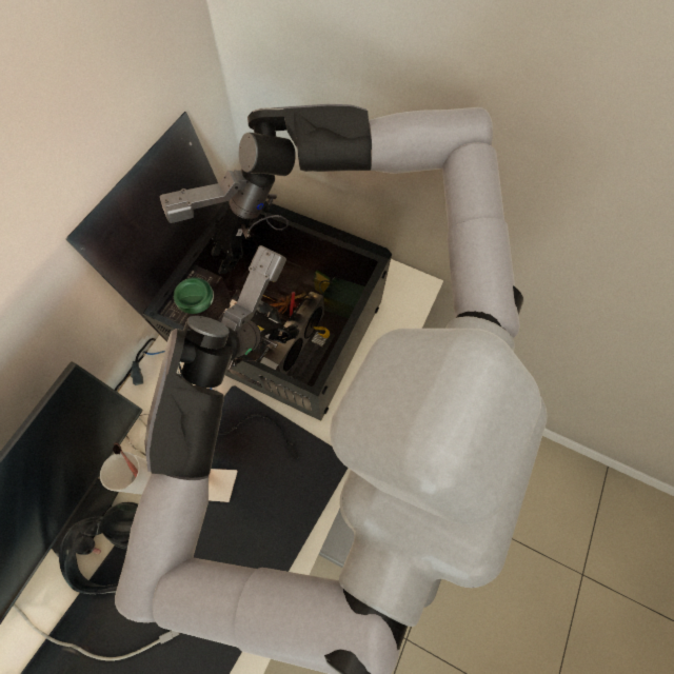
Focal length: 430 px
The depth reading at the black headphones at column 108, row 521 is 87.8 centimeters.
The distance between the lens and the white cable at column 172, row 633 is 83.8 centimeters.
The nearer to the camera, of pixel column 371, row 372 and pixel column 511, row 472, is pixel column 511, row 472.
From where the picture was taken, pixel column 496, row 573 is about 46.3 centimeters away.
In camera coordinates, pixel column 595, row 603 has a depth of 152.9 centimeters.
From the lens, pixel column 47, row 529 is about 81.4 centimeters away.
